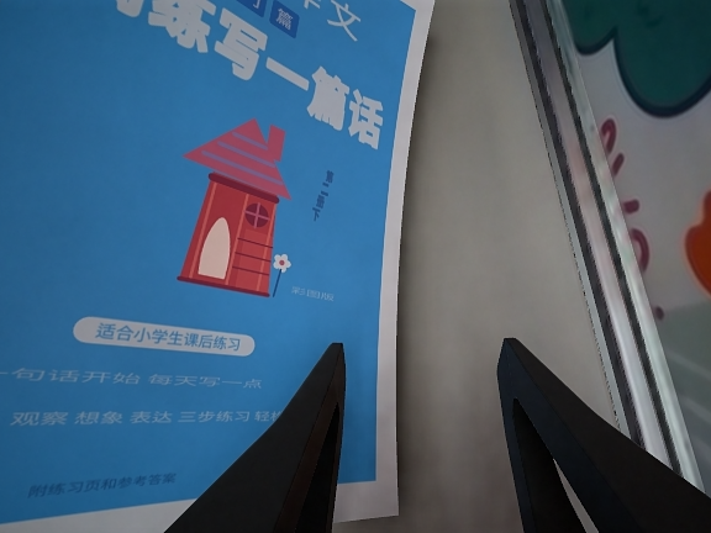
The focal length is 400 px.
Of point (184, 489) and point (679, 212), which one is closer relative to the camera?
point (184, 489)

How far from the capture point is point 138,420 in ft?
0.348

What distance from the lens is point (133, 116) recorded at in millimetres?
115

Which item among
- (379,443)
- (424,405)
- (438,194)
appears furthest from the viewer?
(438,194)

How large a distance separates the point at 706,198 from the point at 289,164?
0.594 feet

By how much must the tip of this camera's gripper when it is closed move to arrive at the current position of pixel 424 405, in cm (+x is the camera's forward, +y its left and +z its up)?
(5.8, -1.1, -3.4)

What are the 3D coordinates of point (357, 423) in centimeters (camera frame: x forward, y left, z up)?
(13.9, -0.1, -5.5)

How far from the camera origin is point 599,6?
0.223 metres

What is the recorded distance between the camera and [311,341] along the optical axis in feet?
0.449

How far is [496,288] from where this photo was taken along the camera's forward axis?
0.569 ft

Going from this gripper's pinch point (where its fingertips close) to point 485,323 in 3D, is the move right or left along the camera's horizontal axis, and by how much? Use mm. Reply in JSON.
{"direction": "right", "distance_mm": 40}

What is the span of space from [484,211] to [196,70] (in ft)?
0.420

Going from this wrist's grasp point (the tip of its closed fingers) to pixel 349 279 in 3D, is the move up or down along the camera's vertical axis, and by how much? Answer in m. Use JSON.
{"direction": "up", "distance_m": 0.020}

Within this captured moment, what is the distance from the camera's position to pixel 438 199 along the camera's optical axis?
18.7 centimetres

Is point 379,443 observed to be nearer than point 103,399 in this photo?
No

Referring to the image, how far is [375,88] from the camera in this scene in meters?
0.171

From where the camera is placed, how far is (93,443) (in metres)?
0.100

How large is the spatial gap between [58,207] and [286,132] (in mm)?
71

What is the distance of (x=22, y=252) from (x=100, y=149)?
0.101 feet

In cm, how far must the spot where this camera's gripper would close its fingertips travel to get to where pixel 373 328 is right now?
4.6

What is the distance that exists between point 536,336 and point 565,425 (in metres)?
0.110

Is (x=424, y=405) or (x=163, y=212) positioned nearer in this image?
(x=163, y=212)

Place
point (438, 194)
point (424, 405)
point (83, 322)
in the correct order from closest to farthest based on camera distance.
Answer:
point (83, 322), point (424, 405), point (438, 194)

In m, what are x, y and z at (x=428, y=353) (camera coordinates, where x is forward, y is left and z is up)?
(0.170, -0.033, -0.038)

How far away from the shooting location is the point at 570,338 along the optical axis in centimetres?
16.4

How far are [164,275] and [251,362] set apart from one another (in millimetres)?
35

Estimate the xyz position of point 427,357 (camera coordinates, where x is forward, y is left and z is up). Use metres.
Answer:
(0.169, -0.032, -0.039)
